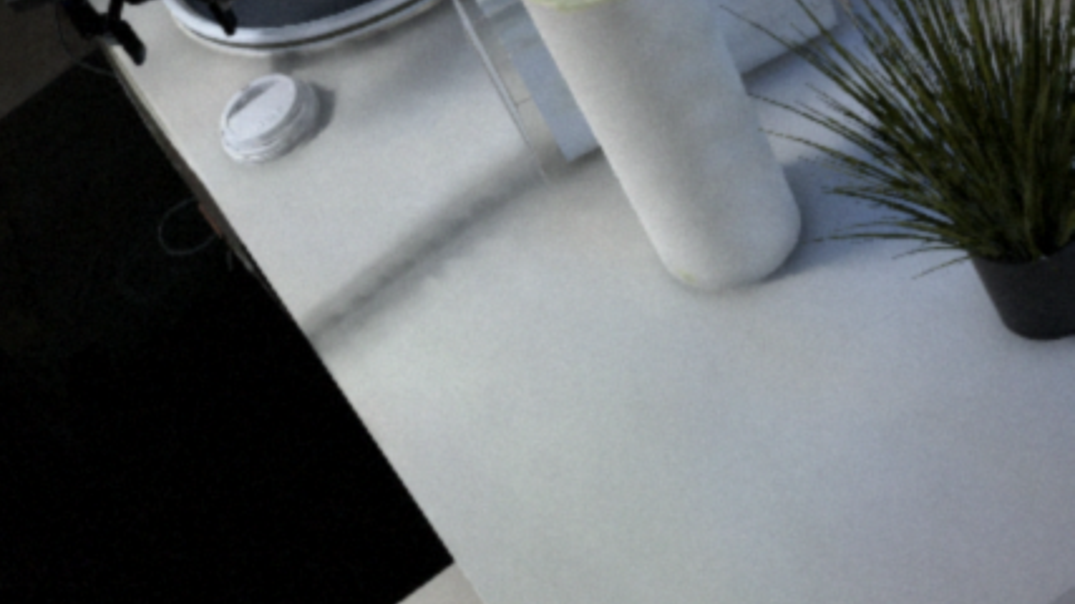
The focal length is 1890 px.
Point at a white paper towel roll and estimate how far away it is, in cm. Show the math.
Position in the image: (681, 91)
Edges: (594, 135), (732, 60)
Size in pixels = sqrt((732 - 594)**2 + (135 - 60)**2) = 157 px
Actual size ~ 10.0 cm
Distance = focal length * actual size / size in pixels = 1890 * 10.0 / 157 = 120.4 cm
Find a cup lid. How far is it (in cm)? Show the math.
Position in the image: (250, 137)
Edges: (228, 153), (300, 80)
Size in pixels = sqrt((300 - 228)**2 + (153 - 80)**2) = 103 px
Actual size ~ 8.9 cm
Distance = focal length * actual size / size in pixels = 1890 * 8.9 / 103 = 163.3 cm
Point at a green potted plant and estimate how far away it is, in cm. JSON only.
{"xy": [1033, 147], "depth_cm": 109.8}
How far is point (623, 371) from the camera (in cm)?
131.1
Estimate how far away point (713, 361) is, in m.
1.28
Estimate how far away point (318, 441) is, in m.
2.64
